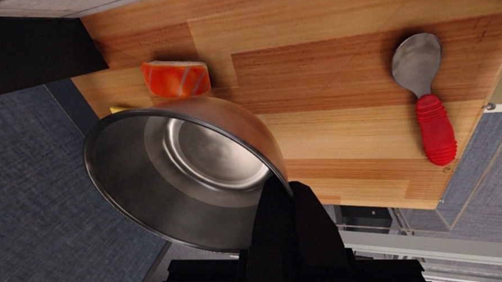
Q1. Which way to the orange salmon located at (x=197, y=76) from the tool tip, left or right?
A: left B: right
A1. A

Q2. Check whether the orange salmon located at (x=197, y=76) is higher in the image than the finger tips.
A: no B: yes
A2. B

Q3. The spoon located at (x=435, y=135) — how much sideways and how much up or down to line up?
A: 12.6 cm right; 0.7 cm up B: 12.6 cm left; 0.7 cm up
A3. A

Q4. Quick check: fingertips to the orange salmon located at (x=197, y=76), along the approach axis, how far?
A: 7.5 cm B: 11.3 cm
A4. A

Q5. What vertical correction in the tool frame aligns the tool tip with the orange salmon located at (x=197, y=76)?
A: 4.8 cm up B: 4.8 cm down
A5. A

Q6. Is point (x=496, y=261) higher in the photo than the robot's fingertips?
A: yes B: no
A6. B

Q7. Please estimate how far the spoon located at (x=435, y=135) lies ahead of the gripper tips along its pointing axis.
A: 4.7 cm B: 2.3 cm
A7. A

